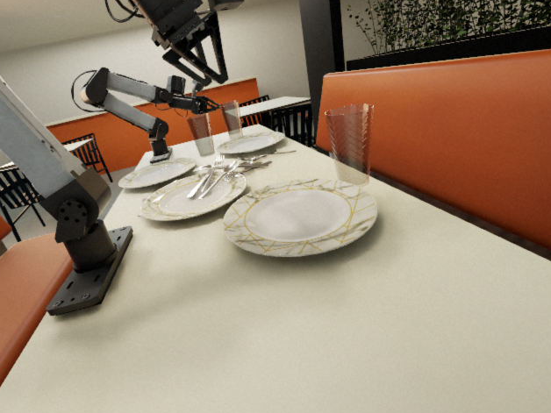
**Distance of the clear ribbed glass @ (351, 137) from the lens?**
About 494 mm.

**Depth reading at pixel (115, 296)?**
I'd estimate 366 mm.

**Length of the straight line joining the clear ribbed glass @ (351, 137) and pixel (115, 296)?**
It comes to 455 mm.

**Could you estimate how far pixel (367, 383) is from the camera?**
247 mm, roughly.

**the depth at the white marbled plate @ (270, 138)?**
988 mm, roughly.

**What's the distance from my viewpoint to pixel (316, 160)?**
730 mm from the camera.

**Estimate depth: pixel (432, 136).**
About 896 mm.

